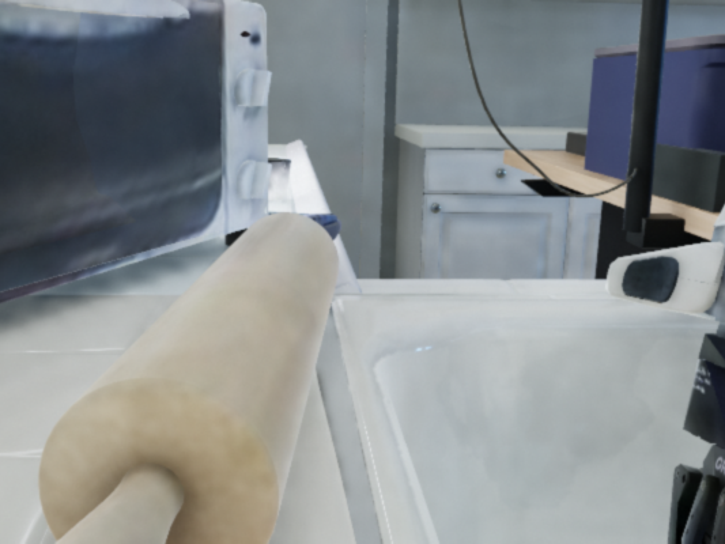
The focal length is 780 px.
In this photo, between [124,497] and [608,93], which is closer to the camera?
[124,497]

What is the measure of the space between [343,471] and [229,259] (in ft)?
0.334

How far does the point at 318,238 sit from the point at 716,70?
2.728ft

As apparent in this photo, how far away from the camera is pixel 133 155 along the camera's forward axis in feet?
1.551

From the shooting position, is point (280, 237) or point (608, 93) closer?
point (280, 237)

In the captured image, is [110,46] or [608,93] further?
[608,93]

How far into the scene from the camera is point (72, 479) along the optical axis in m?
0.187

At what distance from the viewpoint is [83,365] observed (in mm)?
362

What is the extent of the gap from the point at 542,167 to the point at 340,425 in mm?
1377

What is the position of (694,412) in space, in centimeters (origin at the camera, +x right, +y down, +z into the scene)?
(16.0, 6.8, 38.1)

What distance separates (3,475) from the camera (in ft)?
0.845

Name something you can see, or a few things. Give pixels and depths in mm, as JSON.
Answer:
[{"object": "wooden rolling pin", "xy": [151, 415], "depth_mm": 183}]

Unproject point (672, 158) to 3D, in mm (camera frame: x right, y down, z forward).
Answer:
(428, -157, 1087)

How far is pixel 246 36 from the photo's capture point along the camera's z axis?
583mm

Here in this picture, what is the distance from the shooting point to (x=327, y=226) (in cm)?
55.0

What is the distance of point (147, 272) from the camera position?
0.545m

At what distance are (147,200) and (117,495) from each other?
0.345 meters

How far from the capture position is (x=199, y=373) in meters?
0.191
